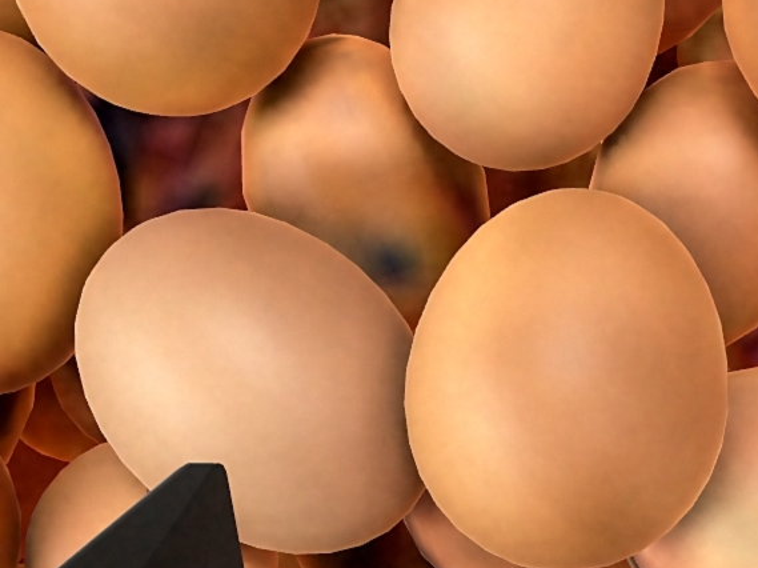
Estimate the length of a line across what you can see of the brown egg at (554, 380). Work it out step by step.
Actual span ≈ 3.8 cm
Edge pixels: (406, 380), (727, 380)
Apparent span = 727 − 406 = 321 px
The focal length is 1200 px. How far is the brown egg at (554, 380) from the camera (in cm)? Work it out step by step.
Depth = focal length × actual span ÷ apparent span = 1200 × 3.8 ÷ 321 = 14.2 cm
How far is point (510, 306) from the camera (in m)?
0.136
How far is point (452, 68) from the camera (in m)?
0.157
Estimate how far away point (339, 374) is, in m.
0.150
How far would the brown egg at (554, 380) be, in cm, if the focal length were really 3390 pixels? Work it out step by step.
Depth = focal length × actual span ÷ apparent span = 3390 × 3.8 ÷ 321 = 40.1 cm
